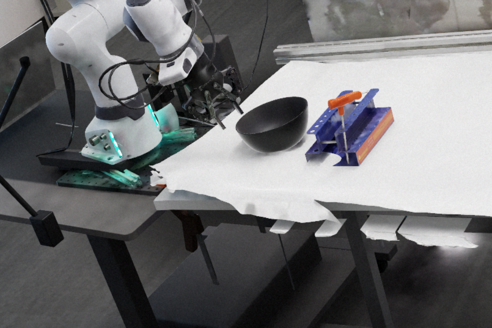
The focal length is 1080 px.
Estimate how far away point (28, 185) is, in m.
2.84
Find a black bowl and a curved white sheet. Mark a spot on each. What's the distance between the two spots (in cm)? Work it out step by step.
Black bowl: pixel (280, 127), depth ≈ 232.1 cm
Curved white sheet: pixel (166, 121), depth ≈ 275.1 cm
Offset across the image ≈ 27.7 cm
Depth offset = 275.1 - 232.1 = 43.0 cm
Distance = √(offset across the image² + depth offset²) = √(27.7² + 43.0²) = 51.1 cm
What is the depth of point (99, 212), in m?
2.60
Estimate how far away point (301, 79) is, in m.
2.68
